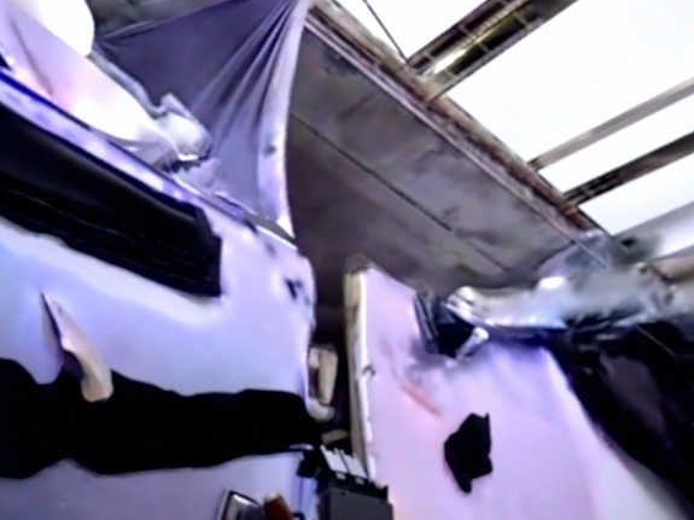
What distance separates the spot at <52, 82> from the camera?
1143 mm
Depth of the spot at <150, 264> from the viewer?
1143 mm
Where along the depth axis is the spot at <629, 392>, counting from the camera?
2154 mm
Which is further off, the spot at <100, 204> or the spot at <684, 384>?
The spot at <684, 384>
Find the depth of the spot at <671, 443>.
2211 mm
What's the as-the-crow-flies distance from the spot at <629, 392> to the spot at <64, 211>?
1716 mm
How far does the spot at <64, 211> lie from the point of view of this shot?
1043 mm
